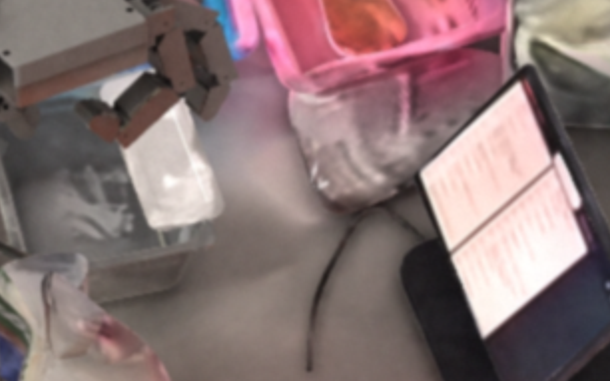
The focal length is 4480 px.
The depth at the greyish-green rounded block located at <581, 24> is 3.49 metres.
From the viewpoint of this photo, the surface at <383, 360> is 3.47 metres away.
Measured from the camera, the black screen device stand located at <497, 304> is 3.40 metres away.
The estimated distance from the black screen device stand located at <497, 304> to the greyish-green rounded block located at <581, 24> is 0.24 metres.
The z-distance from the camera to the surface at <2, 358> is 3.28 metres.
From where the picture was taken, the surface at <36, 188> is about 3.53 metres away.
From the lens, the surface at <188, 148> is about 3.45 metres away.
